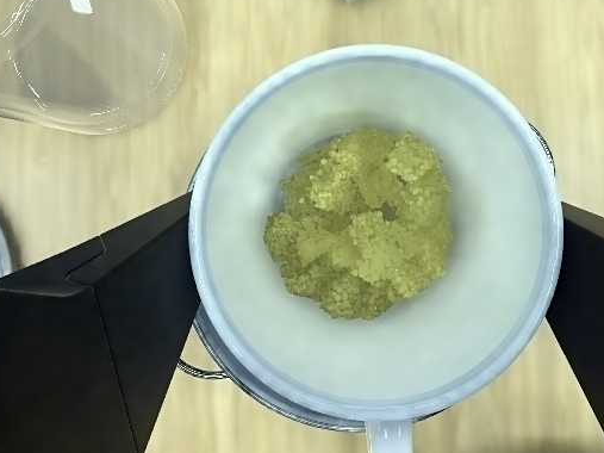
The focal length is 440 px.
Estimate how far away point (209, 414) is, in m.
0.196
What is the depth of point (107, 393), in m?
0.063
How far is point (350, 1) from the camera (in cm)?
20.4
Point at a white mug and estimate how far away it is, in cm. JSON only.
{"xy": [503, 149], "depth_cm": 9.6}
